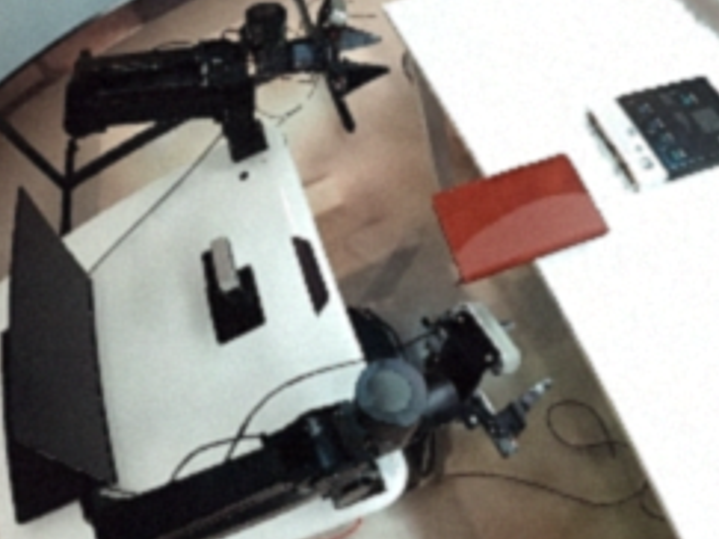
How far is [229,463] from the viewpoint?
450 millimetres

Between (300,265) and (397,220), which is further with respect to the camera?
(397,220)

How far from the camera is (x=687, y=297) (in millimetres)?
618

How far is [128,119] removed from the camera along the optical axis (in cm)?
80.3

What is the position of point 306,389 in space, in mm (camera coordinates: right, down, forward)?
(-75, 159, 705)

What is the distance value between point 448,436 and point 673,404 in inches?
33.23

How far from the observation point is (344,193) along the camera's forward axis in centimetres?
179.9

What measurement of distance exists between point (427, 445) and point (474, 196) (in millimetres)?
728

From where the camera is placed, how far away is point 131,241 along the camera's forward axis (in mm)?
925

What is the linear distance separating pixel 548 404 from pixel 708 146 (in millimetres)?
839

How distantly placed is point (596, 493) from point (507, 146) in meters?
0.922

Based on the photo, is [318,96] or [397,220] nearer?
[397,220]

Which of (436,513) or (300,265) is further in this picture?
(436,513)

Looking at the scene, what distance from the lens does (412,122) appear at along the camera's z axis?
1.874 meters

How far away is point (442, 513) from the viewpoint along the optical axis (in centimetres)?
125.6

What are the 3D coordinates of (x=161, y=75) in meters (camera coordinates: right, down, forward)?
(-0.316, -0.297, 0.757)

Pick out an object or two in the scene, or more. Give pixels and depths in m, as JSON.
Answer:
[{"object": "black book", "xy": [699, 140], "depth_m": 0.695}, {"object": "laptop", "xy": [45, 291], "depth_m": 0.696}, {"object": "red book", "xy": [534, 208], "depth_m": 0.717}]

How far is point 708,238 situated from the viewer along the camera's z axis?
2.119 feet
